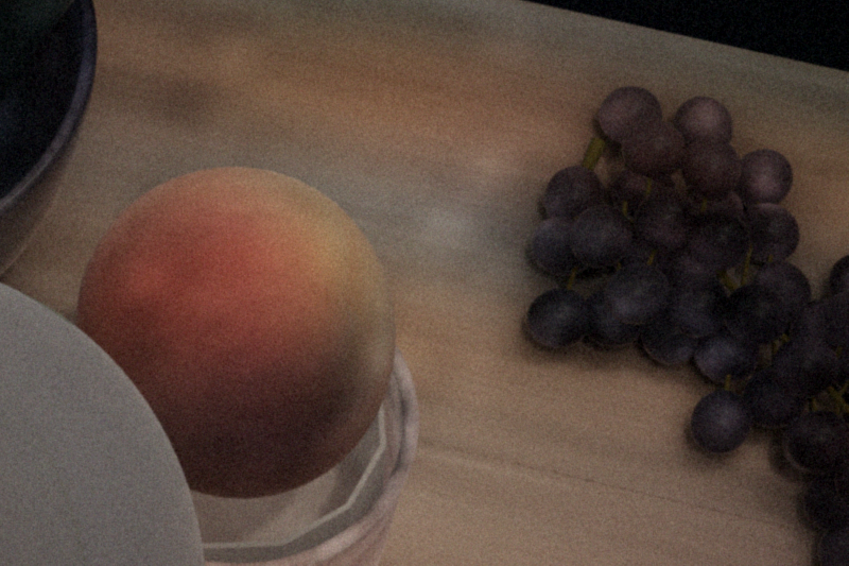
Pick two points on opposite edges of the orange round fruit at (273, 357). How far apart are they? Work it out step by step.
True span: about 7.5 cm
Endpoints: (155, 186), (343, 458)
Apparent span = sqrt((343 - 155)^2 + (458 - 186)^2) = 331 px
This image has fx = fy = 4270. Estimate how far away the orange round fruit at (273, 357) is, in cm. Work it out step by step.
Distance from the camera = focal length * true span / apparent span = 4270 * 7.5 / 331 = 96.8 cm
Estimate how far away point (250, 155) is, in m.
1.184
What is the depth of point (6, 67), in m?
1.125
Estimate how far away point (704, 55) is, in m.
1.205
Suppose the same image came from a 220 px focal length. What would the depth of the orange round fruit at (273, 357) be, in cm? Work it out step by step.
Distance from the camera = focal length * true span / apparent span = 220 * 7.5 / 331 = 5.0 cm
